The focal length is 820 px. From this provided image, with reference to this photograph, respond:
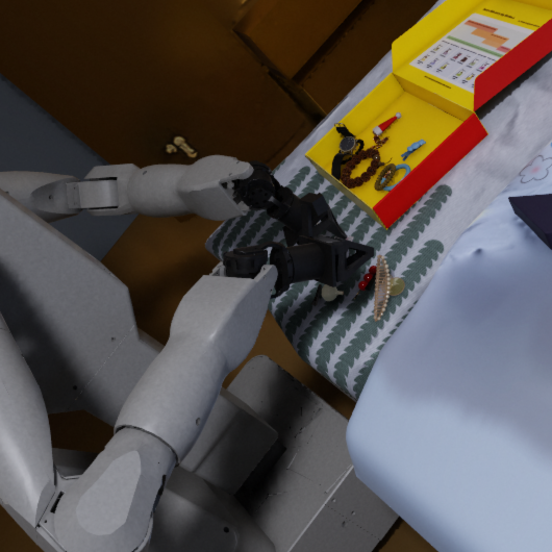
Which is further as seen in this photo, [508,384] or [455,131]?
[455,131]

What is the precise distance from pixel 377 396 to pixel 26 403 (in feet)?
1.600

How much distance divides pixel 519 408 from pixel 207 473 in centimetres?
76.0

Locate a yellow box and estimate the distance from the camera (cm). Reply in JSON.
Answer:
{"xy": [476, 55], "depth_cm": 163.5}

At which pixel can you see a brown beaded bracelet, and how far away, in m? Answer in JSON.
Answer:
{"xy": [348, 169], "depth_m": 1.721}

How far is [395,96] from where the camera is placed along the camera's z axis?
5.922 feet

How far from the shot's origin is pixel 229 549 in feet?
4.853

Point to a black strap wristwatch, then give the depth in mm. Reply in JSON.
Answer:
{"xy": [351, 141], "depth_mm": 1784}

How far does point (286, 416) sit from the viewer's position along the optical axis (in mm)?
1753

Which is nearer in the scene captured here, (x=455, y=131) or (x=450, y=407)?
(x=450, y=407)

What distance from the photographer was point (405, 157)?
5.387 feet

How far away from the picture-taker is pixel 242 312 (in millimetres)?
1141

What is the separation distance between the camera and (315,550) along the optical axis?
155.7 cm

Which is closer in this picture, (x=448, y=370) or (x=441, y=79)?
(x=448, y=370)

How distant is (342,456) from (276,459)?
176 mm

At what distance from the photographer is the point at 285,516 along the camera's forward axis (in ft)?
5.201

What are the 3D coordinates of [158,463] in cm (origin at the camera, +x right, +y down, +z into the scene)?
(-14.2, 22.8, 99.3)

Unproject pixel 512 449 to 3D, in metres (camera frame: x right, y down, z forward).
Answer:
(0.290, 0.212, 0.986)

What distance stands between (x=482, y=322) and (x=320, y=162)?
76.1cm

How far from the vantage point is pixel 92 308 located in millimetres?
1381
